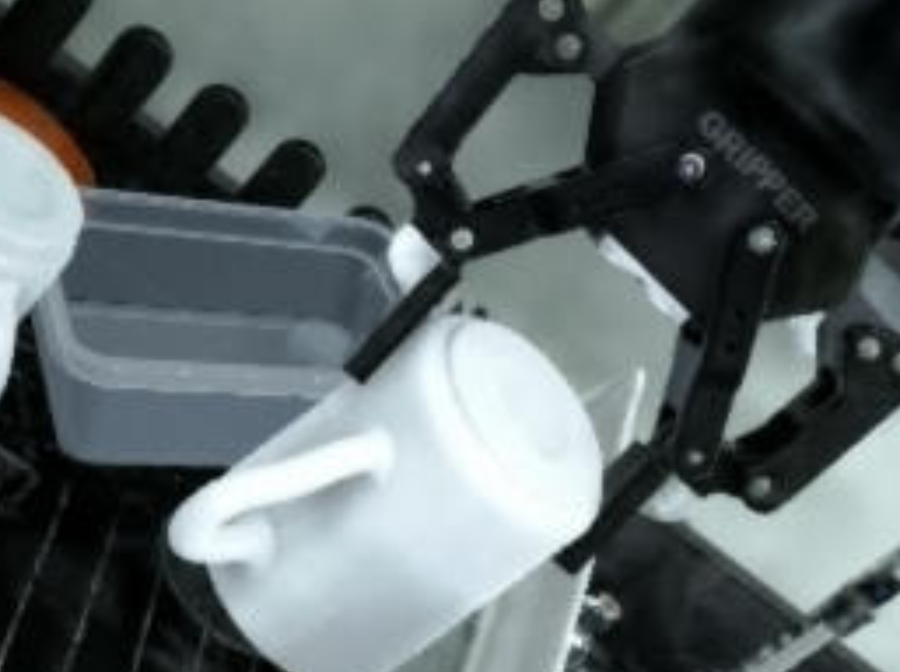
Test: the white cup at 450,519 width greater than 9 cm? nope
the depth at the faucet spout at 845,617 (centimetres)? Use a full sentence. The distance from the camera to the faucet spout at 845,617 is 71.2 cm.
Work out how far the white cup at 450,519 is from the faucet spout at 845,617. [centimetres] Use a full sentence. The white cup at 450,519 and the faucet spout at 845,617 sit about 42.4 cm from each other.
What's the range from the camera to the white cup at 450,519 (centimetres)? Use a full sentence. The distance between the lens and the white cup at 450,519 is 34.0 cm.
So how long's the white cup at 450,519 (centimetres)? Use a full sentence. The physical length of the white cup at 450,519 comes to roughly 10.7 cm.
